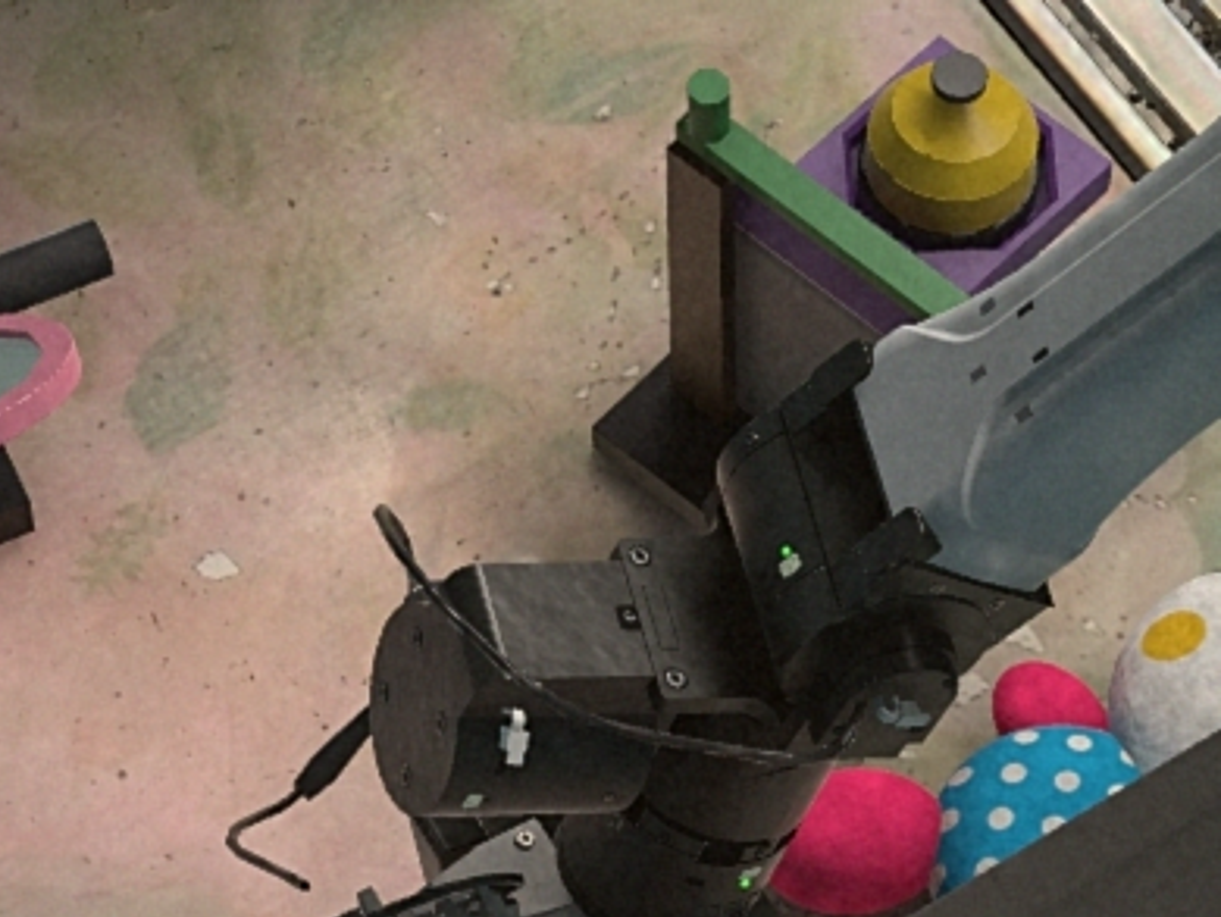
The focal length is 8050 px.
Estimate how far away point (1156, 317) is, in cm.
199.1
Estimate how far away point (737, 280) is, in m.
2.33
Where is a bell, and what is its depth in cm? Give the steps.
Pixel: (931, 133)
Opposite edges: (948, 53), (948, 249)
Apparent span = 249 − 53 = 196 px
Real span ≈ 5.8 cm
Distance = focal length × real span ÷ apparent span = 8050 × 5.8 ÷ 196 = 238.2 cm
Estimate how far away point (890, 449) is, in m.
2.05
